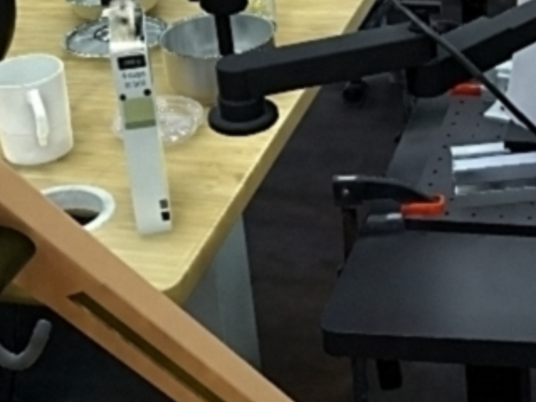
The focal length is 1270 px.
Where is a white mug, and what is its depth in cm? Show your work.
Pixel: (36, 138)
Edges: (21, 55), (37, 164)
Apparent size = sqrt((37 - 21)^2 + (164 - 55)^2) = 110 px
Real size ≈ 10.7 cm
Depth = focal length * real size / apparent size = 1270 * 10.7 / 110 = 123.5 cm
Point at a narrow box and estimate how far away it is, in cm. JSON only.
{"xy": [147, 167], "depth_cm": 102.6}
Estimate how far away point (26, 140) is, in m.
1.164
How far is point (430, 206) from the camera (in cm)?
116.4
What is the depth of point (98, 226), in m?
1.067
